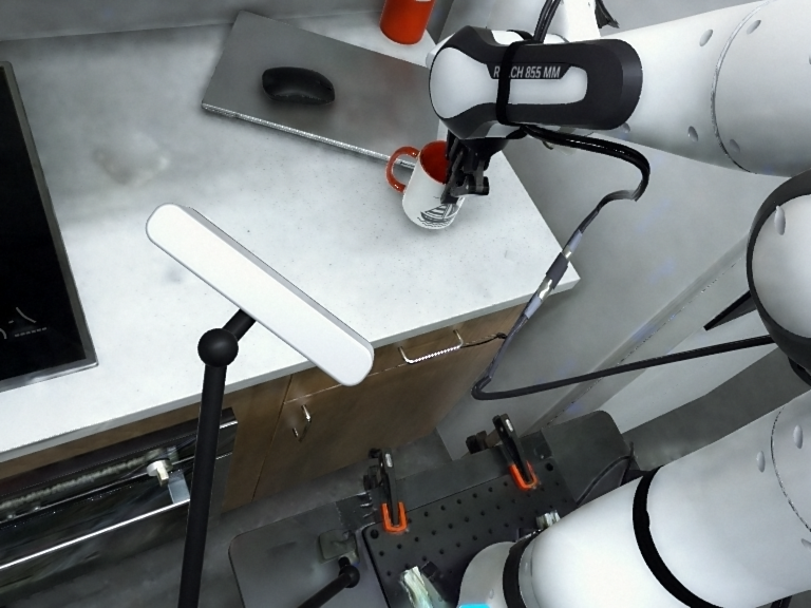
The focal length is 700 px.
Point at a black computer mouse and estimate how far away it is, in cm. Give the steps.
Pixel: (309, 94)
Endpoints: (263, 82), (333, 88)
Apparent size = sqrt((333 - 263)**2 + (88 - 82)**2) = 70 px
Real size ~ 10.9 cm
Distance = focal length * real size / apparent size = 700 * 10.9 / 70 = 109.0 cm
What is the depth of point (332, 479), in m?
1.71
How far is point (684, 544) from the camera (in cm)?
48.4
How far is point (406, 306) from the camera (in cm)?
97.2
